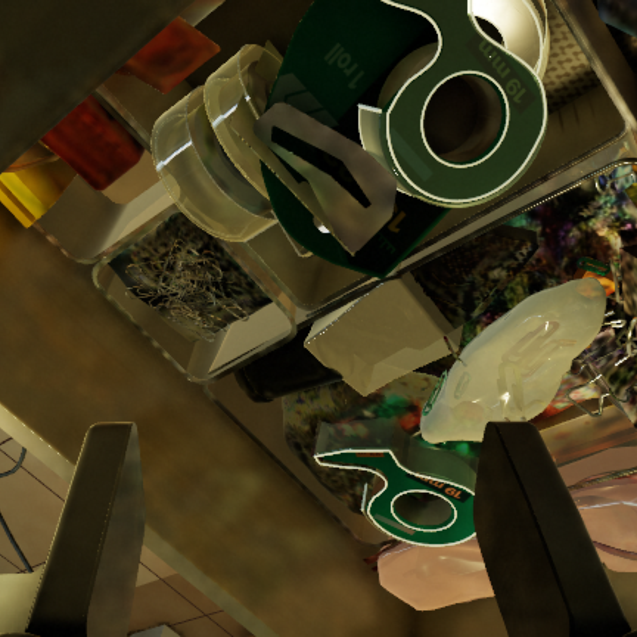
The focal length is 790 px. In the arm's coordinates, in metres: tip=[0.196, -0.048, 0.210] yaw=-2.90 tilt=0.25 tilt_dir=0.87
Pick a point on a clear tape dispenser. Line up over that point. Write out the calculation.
Clear tape dispenser: at (245, 81)
Spot straight below the gripper: (405, 22)
Gap right in the image ≈ -0.057 m
Gap up in the image ≈ -0.021 m
Image right, in the arm's axes = (cos(yaw), sin(yaw)) = (cos(-2.90), sin(-2.90)) = (-0.971, -0.239)
Image up, in the arm's axes = (-sin(yaw), cos(yaw)) = (0.239, -0.971)
Move = gap right * image right + gap up * image up = -0.057 * (-0.971, -0.239) + (-0.021) * (0.239, -0.971) = (0.050, 0.034) m
Target = tip + move = (0.196, -0.048) + (0.050, 0.034) = (0.246, -0.014) m
Distance to move = sqrt(0.050^2 + 0.034^2) = 0.060 m
Lined up before moving (within 0.02 m)? 0.060 >= 0.02, so no
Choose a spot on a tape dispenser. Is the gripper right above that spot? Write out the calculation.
Tape dispenser: at (392, 444)
Spot straight below the gripper: (405, 22)
Gap right in the image ≈ 0.016 m
Gap up in the image ≈ -0.183 m
Image right, in the arm's axes = (cos(yaw), sin(yaw)) = (cos(-2.90), sin(-2.90)) = (-0.971, -0.239)
Image up, in the arm's axes = (-sin(yaw), cos(yaw)) = (0.239, -0.971)
Move = gap right * image right + gap up * image up = 0.016 * (-0.971, -0.239) + (-0.183) * (0.239, -0.971) = (-0.059, 0.174) m
Target = tip + move = (0.196, -0.048) + (-0.059, 0.174) = (0.137, 0.126) m
Distance to move = sqrt((-0.059)^2 + 0.174^2) = 0.184 m
Lined up (within 0.02 m)? 0.184 >= 0.02, so no
